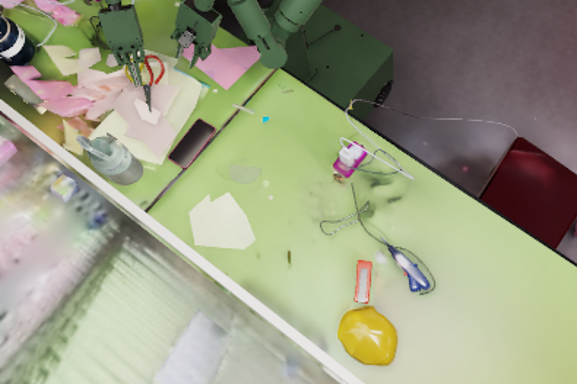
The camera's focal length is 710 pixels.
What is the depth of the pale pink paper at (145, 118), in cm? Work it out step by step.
Actual span ≈ 9.6 cm
Endpoints: (134, 129), (158, 108)
Span in the image = √((158 − 134)² + (129 − 108)²) = 32 px
Distance from the camera = focal length × actual span / span in the image = 710 × 9.6 / 32 = 213.0 cm
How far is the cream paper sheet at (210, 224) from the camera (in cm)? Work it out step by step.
Actual span ≈ 15.6 cm
Endpoints: (191, 228), (246, 218)
Span in the image = √((246 − 191)² + (228 − 218)²) = 56 px
Distance from the camera = focal length × actual span / span in the image = 710 × 15.6 / 56 = 197.8 cm
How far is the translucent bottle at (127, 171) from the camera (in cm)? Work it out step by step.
Actual span ≈ 9.6 cm
Endpoints: (112, 182), (140, 162)
Span in the image = √((140 − 112)² + (182 − 162)²) = 34 px
Distance from the camera = focal length × actual span / span in the image = 710 × 9.6 / 34 = 200.5 cm
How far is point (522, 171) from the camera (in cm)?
242.0
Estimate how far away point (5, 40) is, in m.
2.09
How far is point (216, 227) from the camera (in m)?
1.98
